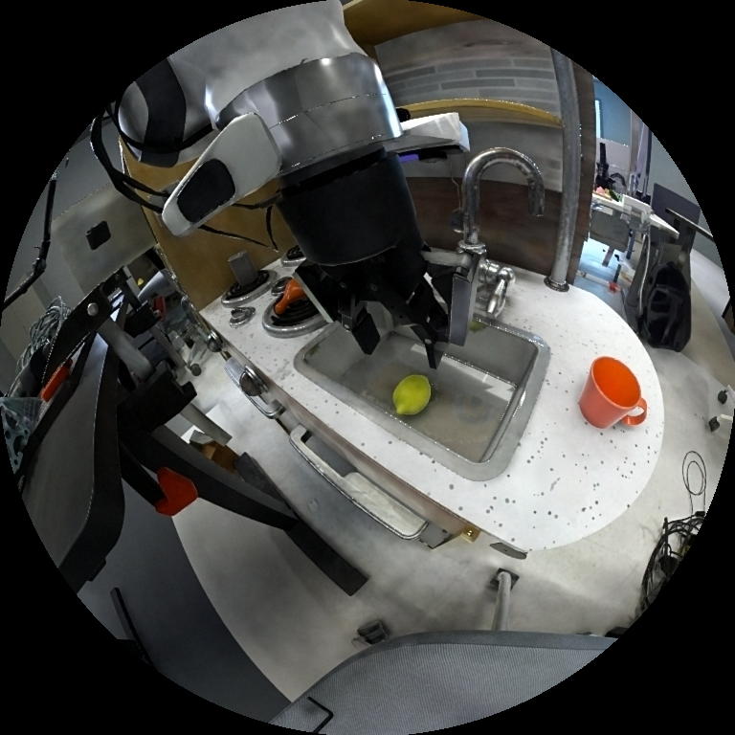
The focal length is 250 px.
**How far is the faucet near (490, 158) to the lemon near (409, 394) in cm? Answer in JSON.**
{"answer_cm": 27.1}

**How far is the dark grey cylinder near (247, 270) to the orange-red cup near (613, 400) in cm? Answer in JSON.**
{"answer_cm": 58.7}

**How far is the spot at pixel (445, 167) to the spot at pixel (549, 552) in cm? Answer in JSON.**
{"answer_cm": 91.0}

**How far is the spot at pixel (171, 511) to the spot at pixel (405, 368) in cm? Answer in JSON.**
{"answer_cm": 35.1}

**How far is the spot at pixel (242, 141) to the spot at pixel (156, 517) in cm? Answer in JSON.**
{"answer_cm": 126.5}

**the faucet near (490, 158) or the dark grey cylinder near (247, 270) nearer to camera
Answer in JSON.**
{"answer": "faucet"}

